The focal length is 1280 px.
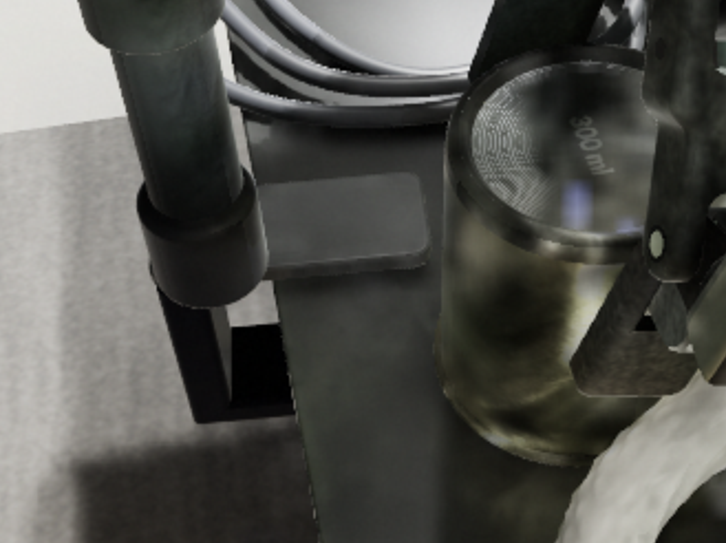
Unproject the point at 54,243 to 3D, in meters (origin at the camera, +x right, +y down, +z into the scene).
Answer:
(-0.358, -0.032, 1.486)

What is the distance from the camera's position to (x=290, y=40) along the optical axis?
14.72 inches

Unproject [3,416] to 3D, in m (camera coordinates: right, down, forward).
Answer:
(-0.374, 0.150, 1.335)

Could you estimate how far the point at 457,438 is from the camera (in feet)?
0.938

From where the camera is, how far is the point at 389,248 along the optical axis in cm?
31.4

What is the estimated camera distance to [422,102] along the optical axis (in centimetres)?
34.6

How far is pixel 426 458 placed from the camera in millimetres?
283

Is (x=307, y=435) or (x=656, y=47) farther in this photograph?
(x=307, y=435)

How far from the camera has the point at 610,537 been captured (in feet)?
0.816

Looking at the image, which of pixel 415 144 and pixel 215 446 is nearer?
pixel 415 144

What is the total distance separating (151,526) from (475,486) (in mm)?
1009

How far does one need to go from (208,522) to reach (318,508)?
39.05 inches

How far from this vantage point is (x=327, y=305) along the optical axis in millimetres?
311

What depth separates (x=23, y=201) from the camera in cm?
153.3

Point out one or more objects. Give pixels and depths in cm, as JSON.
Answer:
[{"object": "grey cable coil", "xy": [382, 73], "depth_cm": 35.5}]

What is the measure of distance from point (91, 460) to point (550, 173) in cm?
111.5

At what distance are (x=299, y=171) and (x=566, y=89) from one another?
4.05 inches
